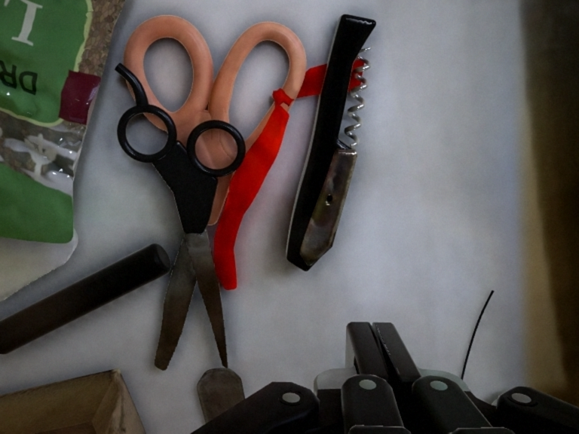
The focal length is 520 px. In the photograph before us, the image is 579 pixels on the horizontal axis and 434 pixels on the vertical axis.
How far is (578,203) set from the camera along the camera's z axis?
282mm

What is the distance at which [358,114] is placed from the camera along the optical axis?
264mm

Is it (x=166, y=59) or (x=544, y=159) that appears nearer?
(x=166, y=59)

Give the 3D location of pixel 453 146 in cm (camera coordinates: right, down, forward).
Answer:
(8.6, -3.7, 27.1)

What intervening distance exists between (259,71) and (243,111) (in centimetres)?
2.1

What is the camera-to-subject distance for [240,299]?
29.3 cm

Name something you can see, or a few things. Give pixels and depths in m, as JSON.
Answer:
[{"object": "black handle", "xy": [47, 311], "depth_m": 0.272}, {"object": "black corkscrew", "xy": [339, 163], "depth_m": 0.255}, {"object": "black scissors", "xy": [173, 163], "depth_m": 0.255}, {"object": "pink-handled scissors", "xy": [298, 81], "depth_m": 0.250}]

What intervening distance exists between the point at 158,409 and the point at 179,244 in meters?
0.11

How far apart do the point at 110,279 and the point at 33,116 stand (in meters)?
0.09

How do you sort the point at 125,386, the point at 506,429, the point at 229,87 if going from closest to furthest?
the point at 506,429 → the point at 229,87 → the point at 125,386

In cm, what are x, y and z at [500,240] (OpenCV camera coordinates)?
(11.7, 1.3, 28.7)

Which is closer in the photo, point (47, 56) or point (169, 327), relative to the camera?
point (47, 56)

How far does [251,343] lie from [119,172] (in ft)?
0.40

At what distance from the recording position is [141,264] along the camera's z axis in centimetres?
26.6

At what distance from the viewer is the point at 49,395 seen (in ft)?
0.95

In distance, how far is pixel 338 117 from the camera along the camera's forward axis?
25.2cm

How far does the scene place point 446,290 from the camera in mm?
295

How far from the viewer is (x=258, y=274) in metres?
0.29
